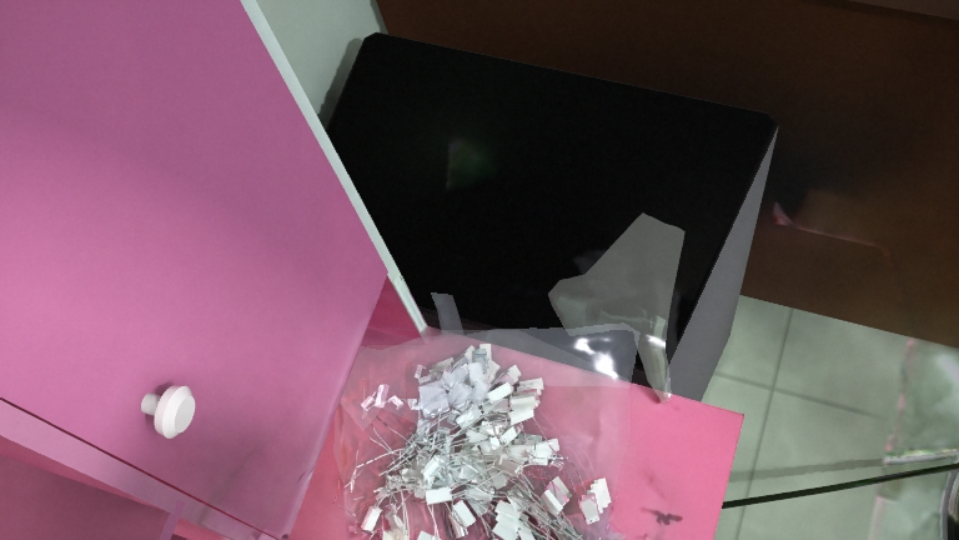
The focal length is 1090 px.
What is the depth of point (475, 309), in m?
1.011
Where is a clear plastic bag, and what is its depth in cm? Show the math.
Location: (617, 293)
Opposite edges: (549, 298), (669, 308)
Size in pixels = sqrt((669 - 549)^2 + (308 - 298)^2) = 120 px
Actual size: about 10.5 cm
Depth = focal length * actual size / size in pixels = 1090 * 10.5 / 120 = 95.4 cm
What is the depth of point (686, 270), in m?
0.997
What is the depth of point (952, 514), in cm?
145.7
